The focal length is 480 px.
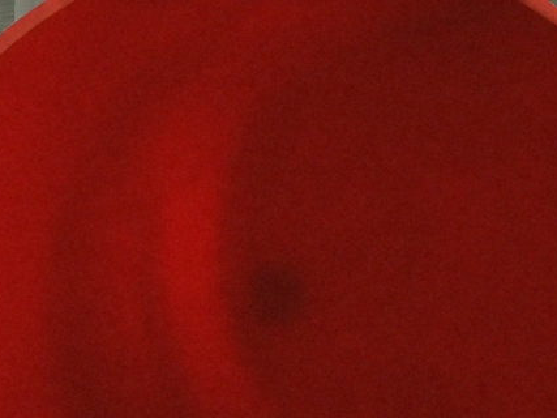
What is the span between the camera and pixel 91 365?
90mm

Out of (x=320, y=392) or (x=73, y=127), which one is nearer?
(x=73, y=127)

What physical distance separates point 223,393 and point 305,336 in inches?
1.18

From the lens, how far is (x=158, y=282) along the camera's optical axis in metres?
0.116

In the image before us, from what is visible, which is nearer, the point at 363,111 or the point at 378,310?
the point at 363,111

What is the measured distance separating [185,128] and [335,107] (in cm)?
2.8

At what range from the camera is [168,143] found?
0.091 metres

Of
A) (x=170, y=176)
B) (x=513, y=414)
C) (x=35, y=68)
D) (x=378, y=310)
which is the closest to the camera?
(x=35, y=68)

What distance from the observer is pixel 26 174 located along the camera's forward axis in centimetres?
5.9

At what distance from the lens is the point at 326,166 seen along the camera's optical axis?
0.112 meters

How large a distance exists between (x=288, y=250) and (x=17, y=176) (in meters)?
0.091

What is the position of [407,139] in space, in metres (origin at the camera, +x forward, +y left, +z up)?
(0.088, -0.023, 0.013)

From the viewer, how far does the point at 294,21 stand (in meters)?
0.059

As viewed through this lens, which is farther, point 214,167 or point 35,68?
point 214,167

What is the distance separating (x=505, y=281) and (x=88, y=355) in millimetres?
76

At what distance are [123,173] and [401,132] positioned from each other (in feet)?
0.167

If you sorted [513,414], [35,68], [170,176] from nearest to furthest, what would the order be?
[35,68]
[513,414]
[170,176]

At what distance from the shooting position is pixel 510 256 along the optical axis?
0.266 feet

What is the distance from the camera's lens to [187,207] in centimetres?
11.5

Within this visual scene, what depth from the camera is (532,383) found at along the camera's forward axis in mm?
75

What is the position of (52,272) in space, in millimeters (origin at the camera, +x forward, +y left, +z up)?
(80, 38, -11)

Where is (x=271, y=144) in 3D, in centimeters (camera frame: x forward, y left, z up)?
(10.5, 0.1, 1.4)

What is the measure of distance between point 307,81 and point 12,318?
0.058 meters
